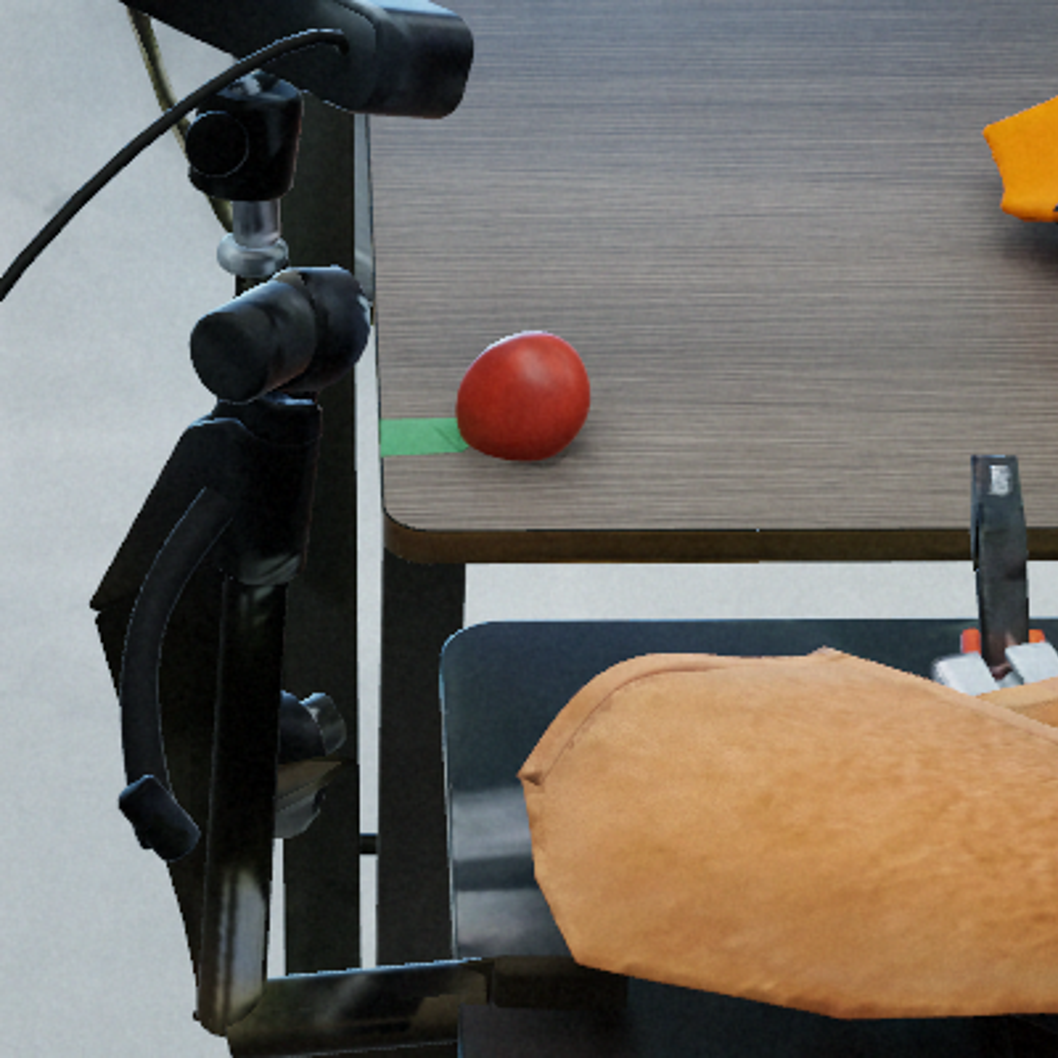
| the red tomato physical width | 5 cm |
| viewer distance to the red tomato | 221 cm |
